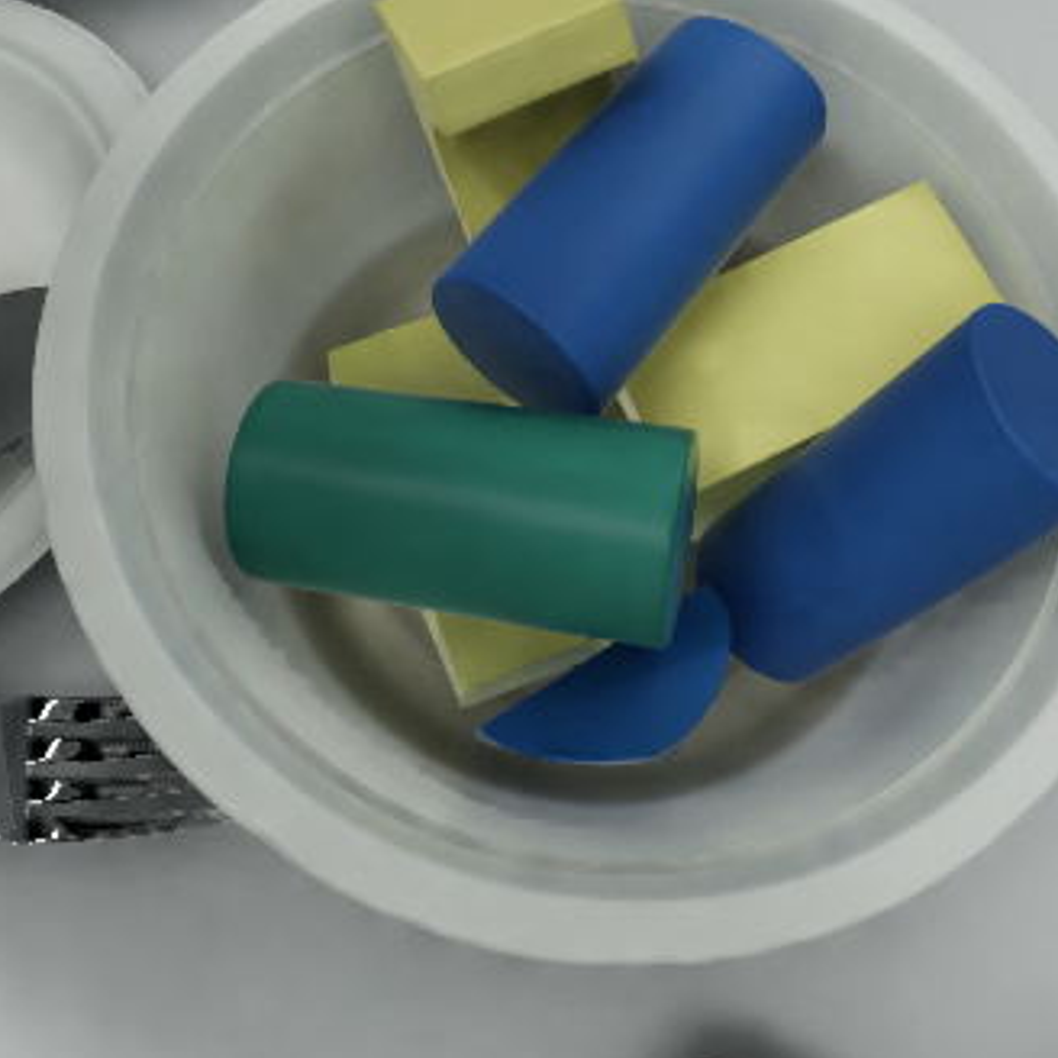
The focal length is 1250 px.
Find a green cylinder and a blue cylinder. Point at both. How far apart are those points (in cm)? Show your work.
Green cylinder: pixel (333, 501), depth: about 16.1 cm
Blue cylinder: pixel (859, 572), depth: about 15.9 cm
Difference across the image: about 7.0 cm
Depth difference = 16.1 - 15.9 = 0.2 cm
Straight-line distance = sqrt(difference across the image^2 + depth difference^2) = sqrt(7.0^2 + 0.2^2) = 7.0 cm
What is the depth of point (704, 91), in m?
0.169
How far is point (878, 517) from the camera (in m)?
0.154
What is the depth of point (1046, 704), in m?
0.136
